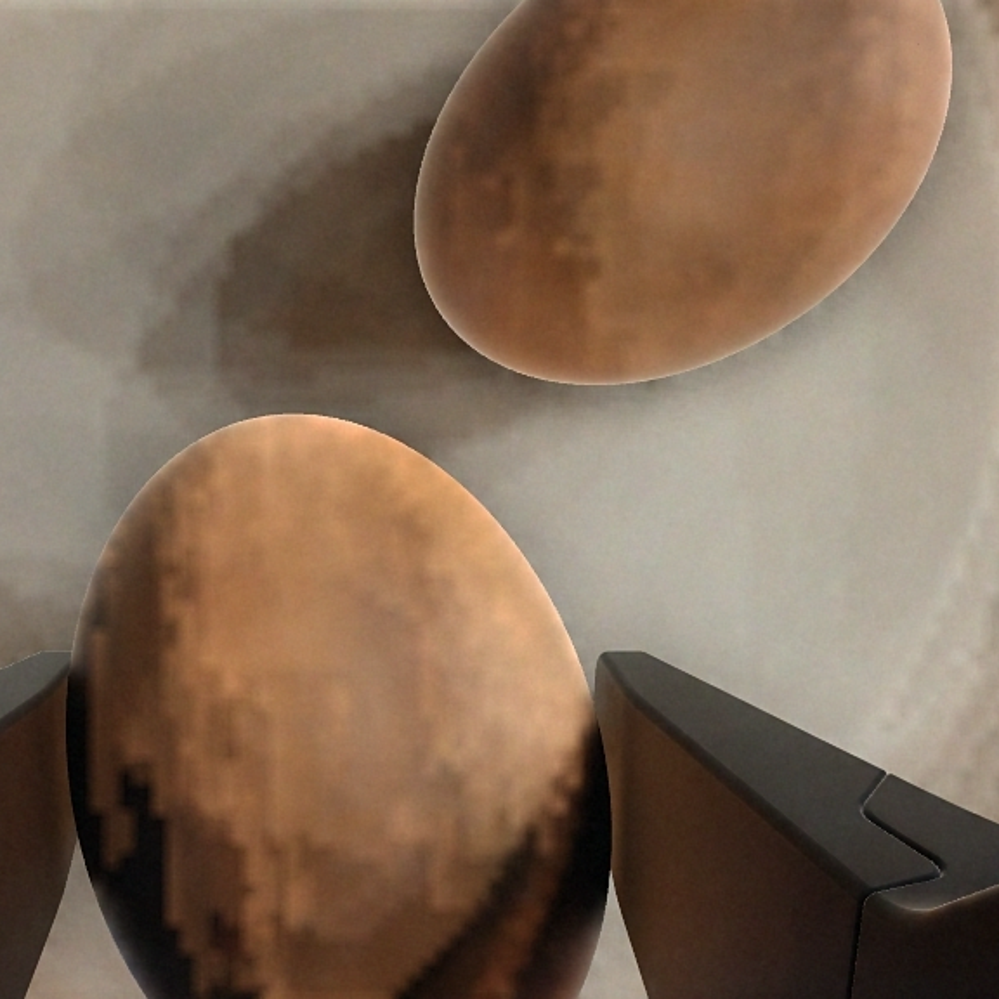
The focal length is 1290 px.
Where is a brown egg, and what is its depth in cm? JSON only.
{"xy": [430, 795], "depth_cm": 8.9}
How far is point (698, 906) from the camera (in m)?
0.086
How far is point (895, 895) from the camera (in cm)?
6.3
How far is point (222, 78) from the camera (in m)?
0.159
